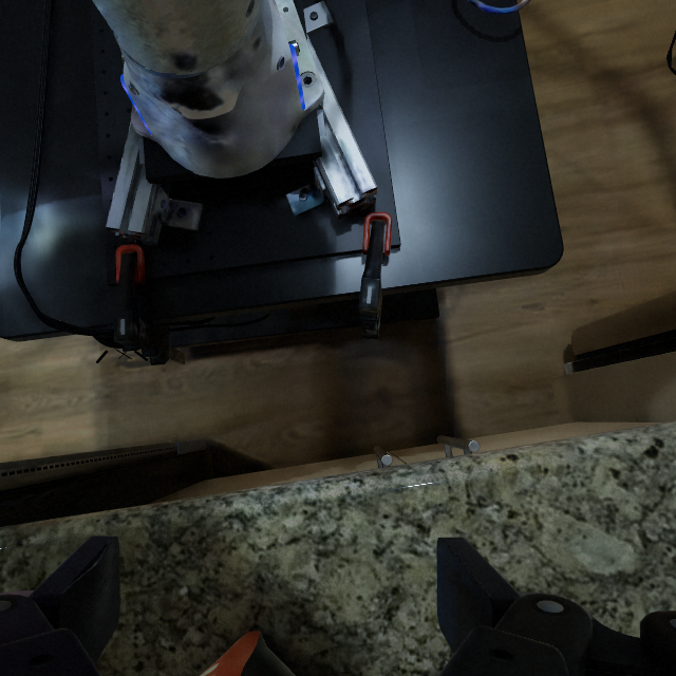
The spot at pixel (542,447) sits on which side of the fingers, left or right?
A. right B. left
A
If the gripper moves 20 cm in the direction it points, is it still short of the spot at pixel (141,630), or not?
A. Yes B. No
A
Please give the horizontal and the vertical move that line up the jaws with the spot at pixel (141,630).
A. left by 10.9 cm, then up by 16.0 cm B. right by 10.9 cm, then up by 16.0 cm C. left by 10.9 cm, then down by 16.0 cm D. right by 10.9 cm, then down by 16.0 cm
C
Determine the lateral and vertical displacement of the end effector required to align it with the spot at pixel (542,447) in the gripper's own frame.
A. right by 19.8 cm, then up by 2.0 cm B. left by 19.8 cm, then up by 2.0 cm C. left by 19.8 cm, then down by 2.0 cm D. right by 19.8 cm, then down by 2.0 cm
D
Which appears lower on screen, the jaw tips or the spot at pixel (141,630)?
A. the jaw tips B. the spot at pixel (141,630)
B
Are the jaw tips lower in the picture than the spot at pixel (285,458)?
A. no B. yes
B
